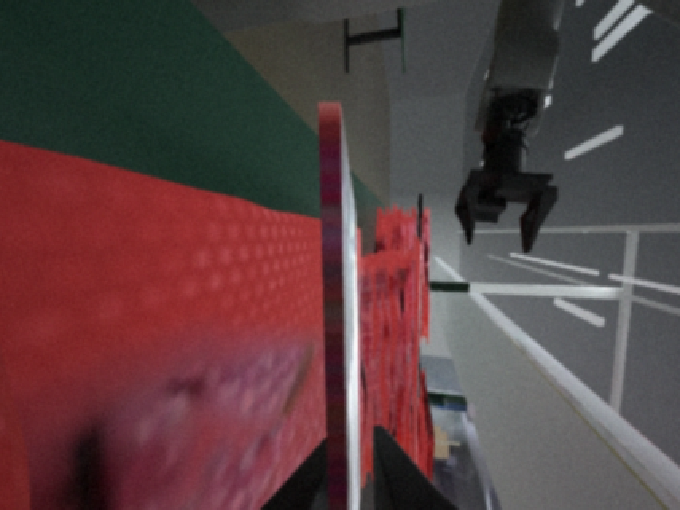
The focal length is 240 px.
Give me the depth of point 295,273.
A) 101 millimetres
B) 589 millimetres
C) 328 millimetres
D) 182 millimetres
A
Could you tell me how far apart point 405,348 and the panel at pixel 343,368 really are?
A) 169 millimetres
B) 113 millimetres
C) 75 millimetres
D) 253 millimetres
D
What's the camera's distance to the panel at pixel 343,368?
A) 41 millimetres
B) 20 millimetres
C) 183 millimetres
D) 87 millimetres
A
